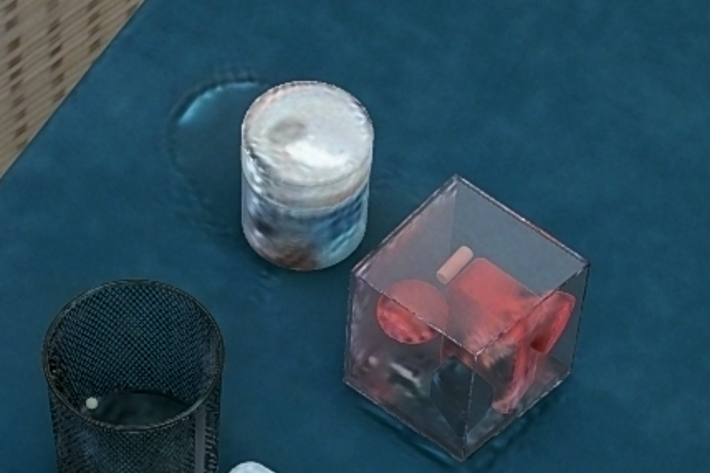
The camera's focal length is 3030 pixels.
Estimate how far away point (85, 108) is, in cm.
170.1
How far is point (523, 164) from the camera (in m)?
1.684
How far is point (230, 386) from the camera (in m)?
1.594
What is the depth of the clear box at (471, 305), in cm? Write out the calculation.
Physical size: about 12.9 cm
Endpoints: (395, 417), (529, 222)
Size in pixels = sqrt((529 - 395)^2 + (417 - 222)^2) = 237 px
Distance from the camera = focal length * physical size / size in pixels = 3030 * 12.9 / 237 = 164.9 cm
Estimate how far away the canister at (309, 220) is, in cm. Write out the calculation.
Physical size: about 6.7 cm
Endpoints: (241, 216), (365, 224)
Size in pixels = sqrt((365 - 241)^2 + (224 - 216)^2) = 124 px
Distance from the camera = focal length * physical size / size in pixels = 3030 * 6.7 / 124 = 163.7 cm
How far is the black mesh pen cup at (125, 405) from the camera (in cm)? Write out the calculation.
Physical size: about 8.3 cm
Endpoints: (50, 405), (219, 405)
Size in pixels = 219 - 50 = 169 px
Distance from the camera = focal length * physical size / size in pixels = 3030 * 8.3 / 169 = 148.8 cm
